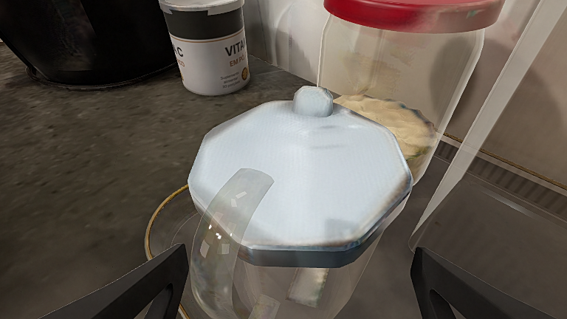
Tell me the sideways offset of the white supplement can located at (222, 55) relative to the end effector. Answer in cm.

Left by 8.7cm.

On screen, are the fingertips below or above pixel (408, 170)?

Below.

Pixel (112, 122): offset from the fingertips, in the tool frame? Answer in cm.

Left by 20.9cm, down by 1.2cm, forward by 21.7cm.

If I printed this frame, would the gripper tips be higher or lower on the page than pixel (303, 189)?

Lower.

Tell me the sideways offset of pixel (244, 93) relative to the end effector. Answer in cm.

Left by 6.7cm.

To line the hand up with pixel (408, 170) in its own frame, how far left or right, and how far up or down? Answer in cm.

Right by 4.0cm, up by 3.5cm.

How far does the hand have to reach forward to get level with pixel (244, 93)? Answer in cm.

About 28.2cm.

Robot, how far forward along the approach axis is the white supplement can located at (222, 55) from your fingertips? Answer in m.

About 0.262m.

